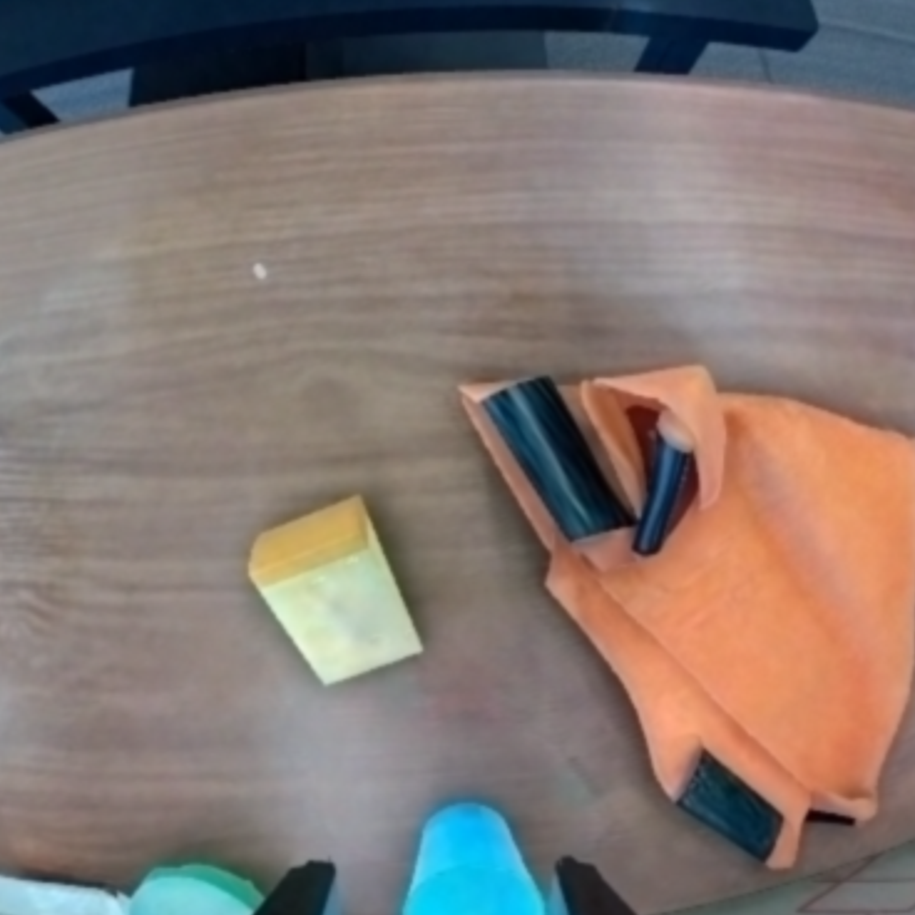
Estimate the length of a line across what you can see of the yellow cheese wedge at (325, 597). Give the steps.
Actual size ≈ 3.9 cm
Edges: (278, 617), (390, 572)
Size in the image = √((390 − 278)² + (617 − 572)²) = 121 px
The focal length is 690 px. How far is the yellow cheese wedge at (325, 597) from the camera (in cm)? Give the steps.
Distance = focal length × actual size ÷ size in the image = 690 × 3.9 ÷ 121 = 22.2 cm
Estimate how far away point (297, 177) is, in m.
0.239
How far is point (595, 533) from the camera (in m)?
0.205
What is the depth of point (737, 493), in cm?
22.1
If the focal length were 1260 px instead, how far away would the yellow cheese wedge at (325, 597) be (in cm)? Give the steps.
Distance = focal length × actual size ÷ size in the image = 1260 × 3.9 ÷ 121 = 40.6 cm
